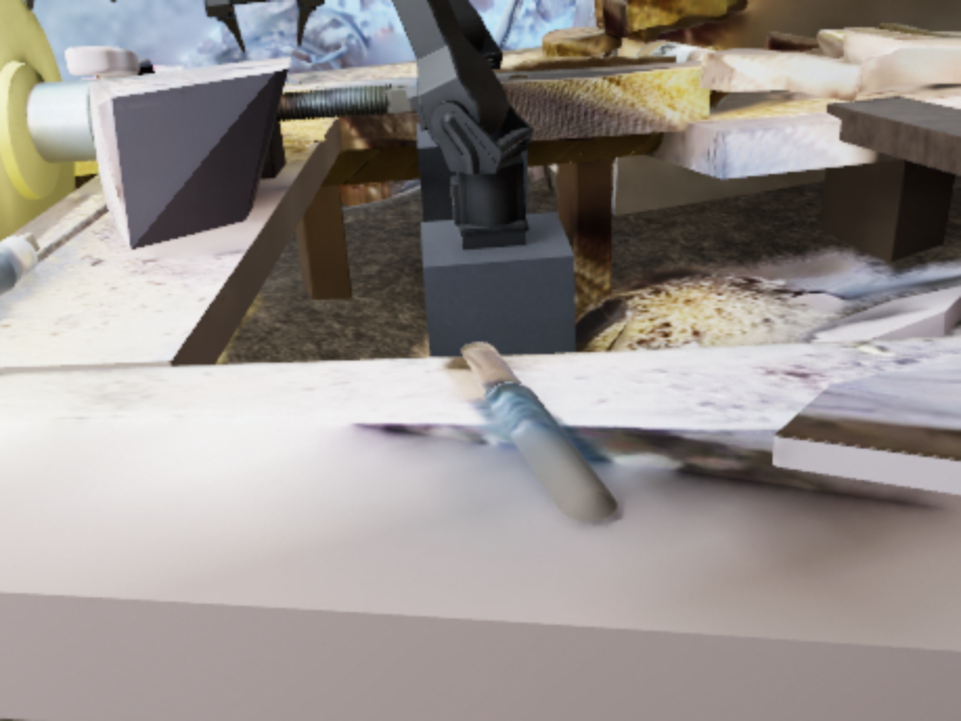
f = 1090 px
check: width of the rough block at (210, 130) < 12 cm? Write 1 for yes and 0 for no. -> 0
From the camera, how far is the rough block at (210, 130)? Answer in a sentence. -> The photo places the rough block at (210, 130) at a depth of 107.2 cm.
